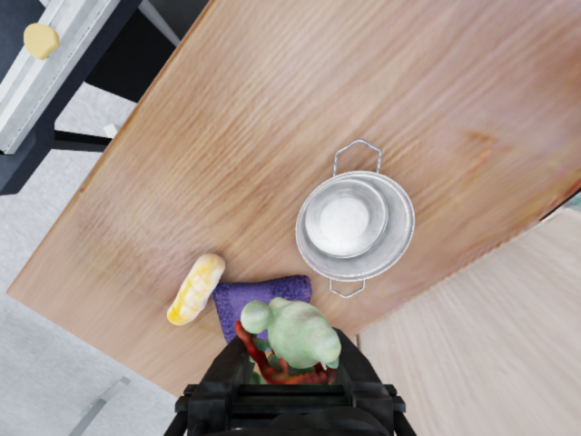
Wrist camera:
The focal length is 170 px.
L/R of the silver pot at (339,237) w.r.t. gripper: Right
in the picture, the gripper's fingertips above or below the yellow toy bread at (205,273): Below
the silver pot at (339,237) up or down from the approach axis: Up
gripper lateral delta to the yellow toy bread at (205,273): 3.3 inches to the left
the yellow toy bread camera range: 6.6 inches
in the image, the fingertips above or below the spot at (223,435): Above
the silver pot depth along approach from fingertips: 2.0 inches
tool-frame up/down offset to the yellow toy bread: 1.4 inches up
